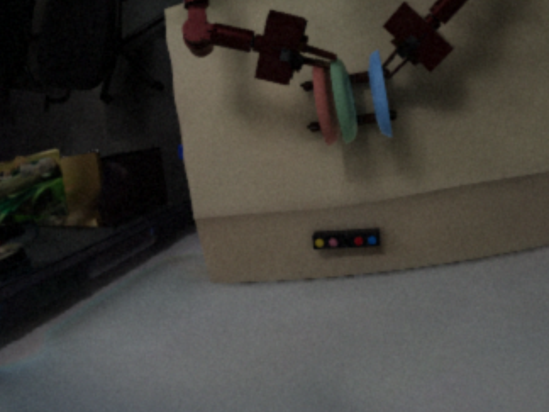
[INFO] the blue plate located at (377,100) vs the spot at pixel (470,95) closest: the blue plate located at (377,100)
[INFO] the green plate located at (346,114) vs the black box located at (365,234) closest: the green plate
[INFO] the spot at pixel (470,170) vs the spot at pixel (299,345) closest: the spot at pixel (299,345)
